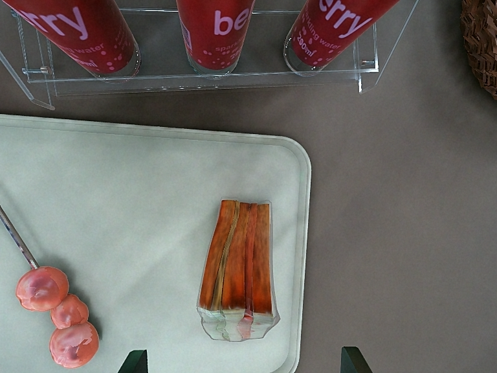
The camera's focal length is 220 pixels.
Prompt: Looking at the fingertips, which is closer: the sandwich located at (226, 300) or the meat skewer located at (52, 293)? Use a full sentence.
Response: If you compare the sandwich located at (226, 300) and the meat skewer located at (52, 293), the one nearest the gripper jaws is the sandwich.

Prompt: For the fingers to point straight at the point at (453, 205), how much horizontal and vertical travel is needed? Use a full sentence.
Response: Before approaching the point at (453, 205), the arm must first move 10.4 inches right and 1.5 inches up.

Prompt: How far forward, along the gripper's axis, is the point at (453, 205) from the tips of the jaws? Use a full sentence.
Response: The approach-axis offset between the TCP and the point at (453, 205) is 6.9 inches.

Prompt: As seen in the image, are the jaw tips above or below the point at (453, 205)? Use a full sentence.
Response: In the image, the jaw tips are below the point at (453, 205).

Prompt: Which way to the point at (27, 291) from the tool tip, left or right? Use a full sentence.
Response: Relative to my fingers, the point at (27, 291) is on my left.

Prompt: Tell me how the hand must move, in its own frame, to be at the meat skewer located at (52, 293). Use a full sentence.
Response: It's 6.2 inches left, 0.6 inches down and 2.7 inches forward in the gripper's frame.

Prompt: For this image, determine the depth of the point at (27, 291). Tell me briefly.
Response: The camera depth at the point at (27, 291) is 6.7 inches.

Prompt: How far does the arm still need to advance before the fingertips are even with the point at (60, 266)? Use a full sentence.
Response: In the pointing direction, the distance still to close between the jaws and the point at (60, 266) is 3.5 inches.

